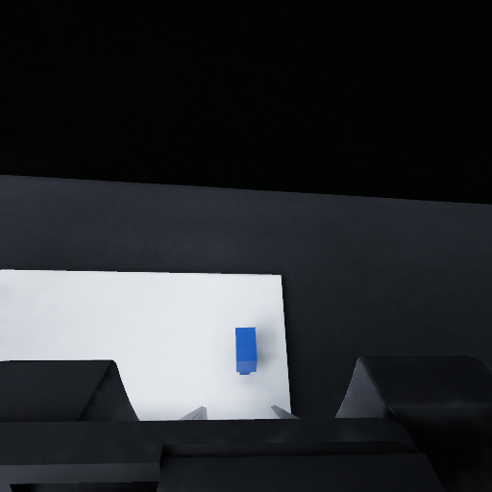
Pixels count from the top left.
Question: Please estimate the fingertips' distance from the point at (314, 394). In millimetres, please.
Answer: I'd put it at 75 mm.

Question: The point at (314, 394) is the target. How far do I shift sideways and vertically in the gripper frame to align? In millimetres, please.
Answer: The gripper should go 47 mm to the right and 37 mm down.

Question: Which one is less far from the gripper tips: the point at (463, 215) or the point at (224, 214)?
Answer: The point at (224, 214) is nearer.

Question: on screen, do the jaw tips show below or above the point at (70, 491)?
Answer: The jaw tips appear above the point at (70, 491) in the photo.

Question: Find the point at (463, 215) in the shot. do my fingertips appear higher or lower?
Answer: The fingertips are lower in the shot.

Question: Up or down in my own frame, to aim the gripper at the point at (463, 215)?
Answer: In the gripper's frame, pointing straight at the point at (463, 215) requires the gripper to move up.

